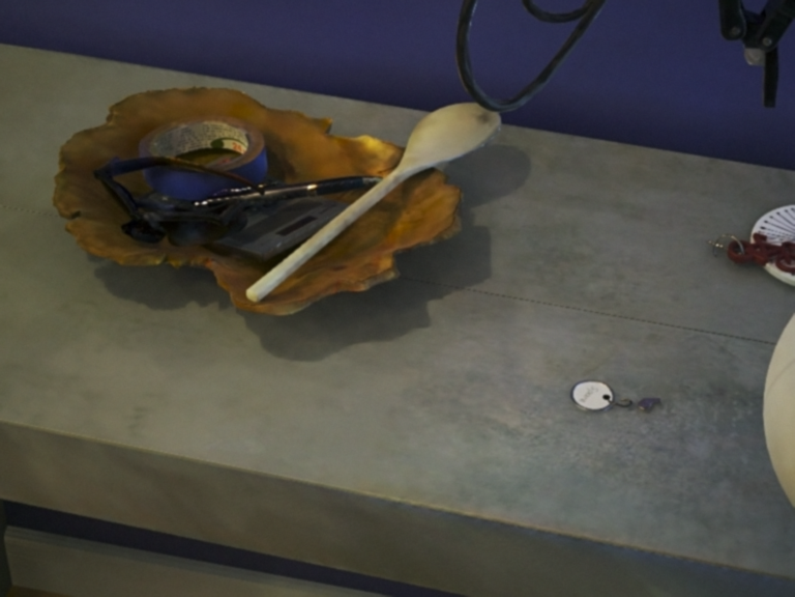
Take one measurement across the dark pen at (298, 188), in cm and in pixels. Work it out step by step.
Actual span ≈ 14.4 cm
Endpoints: (194, 203), (382, 177)
Apparent span = sqrt((382 - 194)^2 + (203 - 177)^2) = 190 px
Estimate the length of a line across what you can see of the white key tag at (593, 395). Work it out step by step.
Actual span ≈ 4.4 cm
Endpoints: (570, 392), (632, 401)
Apparent span = sqrt((632 - 570)^2 + (401 - 392)^2) = 63 px
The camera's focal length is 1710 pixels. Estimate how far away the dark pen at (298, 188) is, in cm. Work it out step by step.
Distance from the camera = focal length * actual span / apparent span = 1710 * 14.4 / 190 = 129.6 cm
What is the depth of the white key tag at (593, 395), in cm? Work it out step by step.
Distance from the camera = focal length * actual span / apparent span = 1710 * 4.4 / 63 = 119.4 cm
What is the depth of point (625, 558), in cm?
110.7
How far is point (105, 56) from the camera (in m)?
1.517
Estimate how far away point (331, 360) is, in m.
1.225
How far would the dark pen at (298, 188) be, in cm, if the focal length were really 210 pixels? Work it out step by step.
Distance from the camera = focal length * actual span / apparent span = 210 * 14.4 / 190 = 15.9 cm
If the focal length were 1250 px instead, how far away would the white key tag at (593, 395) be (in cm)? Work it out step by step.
Distance from the camera = focal length * actual span / apparent span = 1250 * 4.4 / 63 = 87.3 cm
